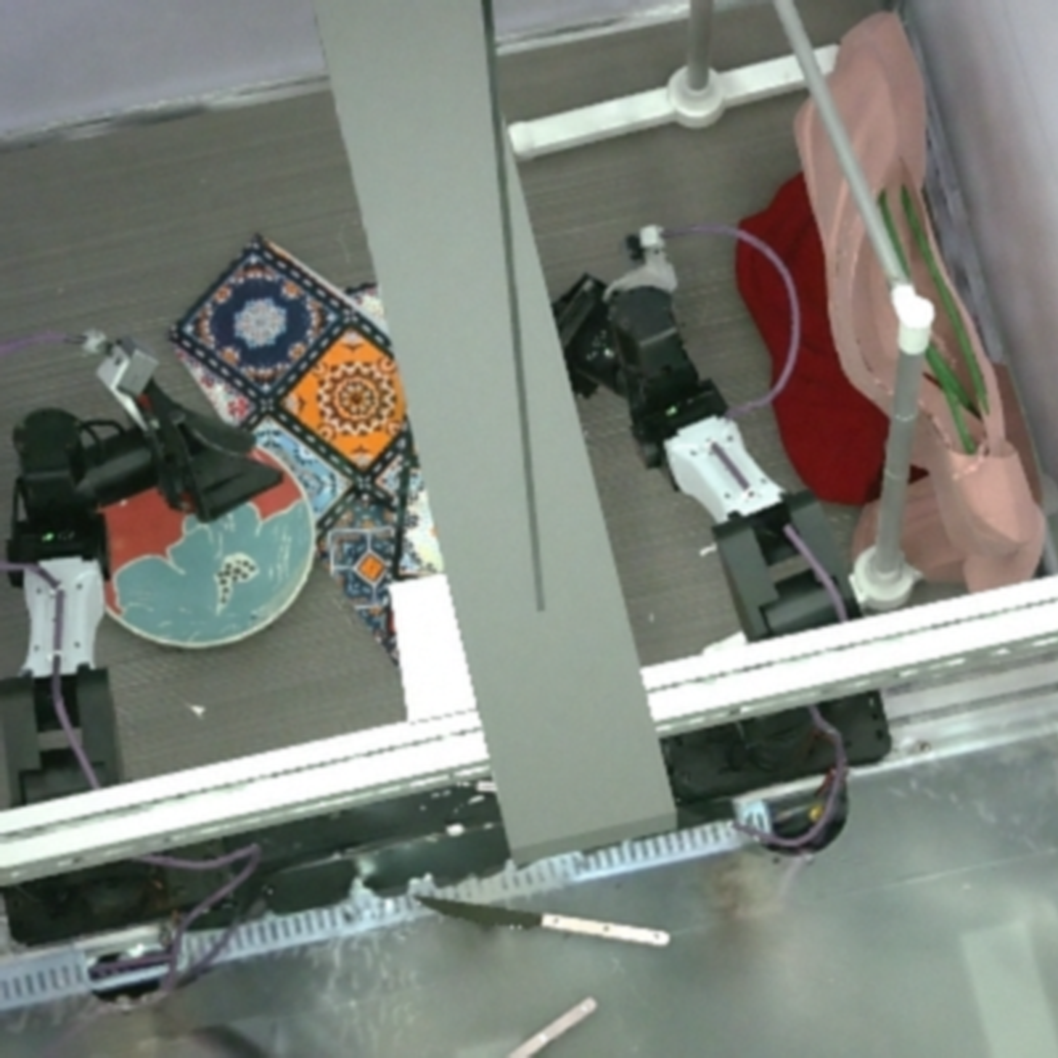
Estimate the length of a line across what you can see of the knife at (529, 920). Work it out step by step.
Real span ≈ 22.3 cm
Edge pixels: (423, 905), (668, 941)
Span in the image = √((668 - 423)² + (941 - 905)²) = 248 px
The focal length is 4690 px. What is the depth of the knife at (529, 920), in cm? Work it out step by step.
Distance = focal length · real span / span in the image = 4690 · 22.3 / 248 = 421.7 cm
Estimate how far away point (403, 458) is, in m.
4.378
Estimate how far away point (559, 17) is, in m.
4.589
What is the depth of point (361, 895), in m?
4.224
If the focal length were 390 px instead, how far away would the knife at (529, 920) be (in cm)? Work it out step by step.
Distance = focal length · real span / span in the image = 390 · 22.3 / 248 = 35.1 cm
